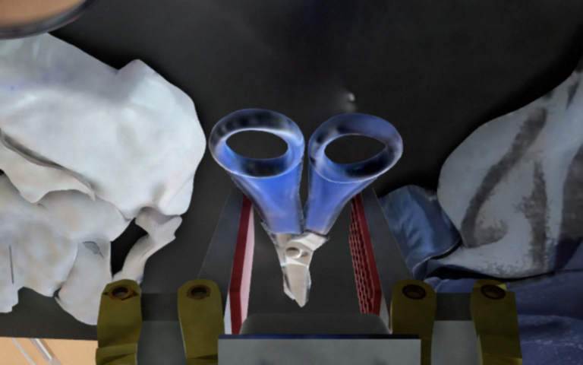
- Relative to the gripper, is pixel 102,273 on the left?
A: No B: Yes
- B
- Please give the horizontal and the vertical move that line up the jaws with the blue handled scissors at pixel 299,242. Report lengths in cm.
- 0.1 cm to the left, then 1.4 cm down.
- What's the along-axis gap between the gripper tips and pixel 102,273?
A: 12.8 cm B: 22.5 cm
- A
- Distance the end effector must still advance to draw level with the blue handled scissors? Report lengths in cm.
- 0.6 cm.
- From the camera's perspective on the wrist, up or down to point at pixel 259,267?
A: up B: down
- B
- Where is pixel 29,128 relative to my fingertips, in my own frame?
A: 12.9 cm to the right, then 0.3 cm up, then 7.9 cm forward B: 12.9 cm to the left, then 0.3 cm up, then 7.9 cm forward
- B
